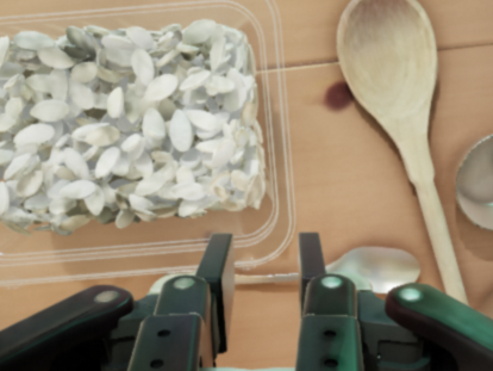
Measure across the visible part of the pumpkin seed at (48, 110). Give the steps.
True size ≈ 1.9 cm
Endpoints: (31, 110), (69, 110)
Apparent size = 69 - 31 = 38 px
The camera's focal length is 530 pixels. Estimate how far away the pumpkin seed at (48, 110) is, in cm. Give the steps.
Distance = focal length × true size / apparent size = 530 × 1.9 / 38 = 26.5 cm
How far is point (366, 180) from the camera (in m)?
0.334
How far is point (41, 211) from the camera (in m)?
0.287
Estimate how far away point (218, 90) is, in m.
0.263
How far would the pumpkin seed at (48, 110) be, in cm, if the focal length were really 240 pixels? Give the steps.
Distance = focal length × true size / apparent size = 240 × 1.9 / 38 = 12.0 cm
